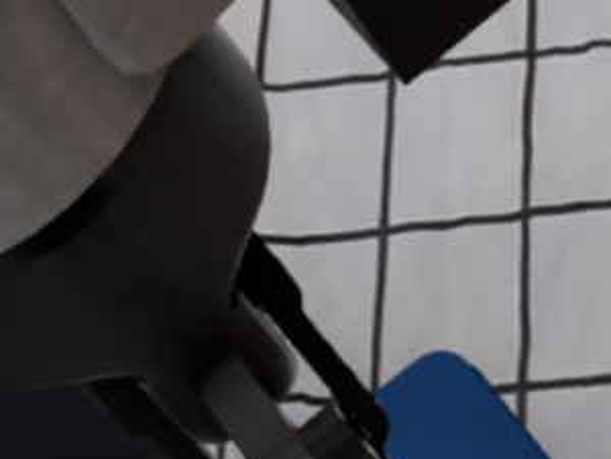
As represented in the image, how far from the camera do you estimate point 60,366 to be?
0.43 m

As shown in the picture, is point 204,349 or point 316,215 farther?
point 316,215

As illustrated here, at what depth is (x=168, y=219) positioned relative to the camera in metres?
0.42

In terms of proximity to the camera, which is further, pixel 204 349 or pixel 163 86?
pixel 204 349

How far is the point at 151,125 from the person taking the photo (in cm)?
40.8

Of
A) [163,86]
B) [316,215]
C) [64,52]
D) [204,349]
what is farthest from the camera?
[316,215]

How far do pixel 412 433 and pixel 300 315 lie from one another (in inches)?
5.15

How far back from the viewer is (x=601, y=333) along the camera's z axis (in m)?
0.65

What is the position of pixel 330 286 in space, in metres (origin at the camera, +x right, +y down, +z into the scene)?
(0.007, 0.015, 0.686)

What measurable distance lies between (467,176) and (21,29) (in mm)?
328

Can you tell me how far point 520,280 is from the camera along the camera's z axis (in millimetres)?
668

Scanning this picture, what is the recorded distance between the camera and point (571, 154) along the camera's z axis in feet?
2.23

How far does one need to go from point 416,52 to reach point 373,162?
0.955ft

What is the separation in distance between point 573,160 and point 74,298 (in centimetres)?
28.2

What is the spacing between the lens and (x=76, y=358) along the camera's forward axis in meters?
0.43

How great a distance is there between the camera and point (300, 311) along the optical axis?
46.7 cm

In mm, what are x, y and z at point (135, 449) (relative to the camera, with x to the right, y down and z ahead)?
(-58, 74, 908)

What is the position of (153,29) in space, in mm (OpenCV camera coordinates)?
(-22, -29, 386)

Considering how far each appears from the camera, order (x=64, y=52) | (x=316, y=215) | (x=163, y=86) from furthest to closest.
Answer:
(x=316, y=215) > (x=163, y=86) > (x=64, y=52)

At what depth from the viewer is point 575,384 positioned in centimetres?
64.9

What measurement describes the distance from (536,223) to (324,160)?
0.212 feet

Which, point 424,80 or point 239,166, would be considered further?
point 424,80

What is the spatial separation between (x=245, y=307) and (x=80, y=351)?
0.03 meters
